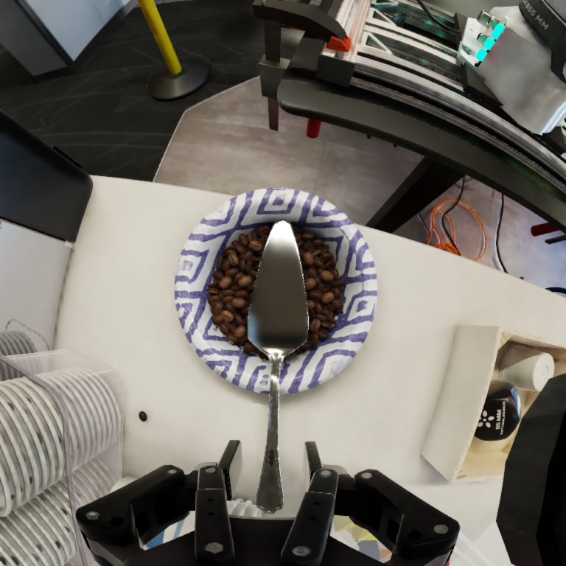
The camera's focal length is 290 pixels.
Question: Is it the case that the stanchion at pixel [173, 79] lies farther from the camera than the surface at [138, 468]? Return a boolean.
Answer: True

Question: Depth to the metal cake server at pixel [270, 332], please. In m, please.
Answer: 0.209 metres

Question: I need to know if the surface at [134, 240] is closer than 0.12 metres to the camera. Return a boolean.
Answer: False

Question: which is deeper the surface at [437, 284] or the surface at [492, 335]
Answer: The surface at [437, 284]

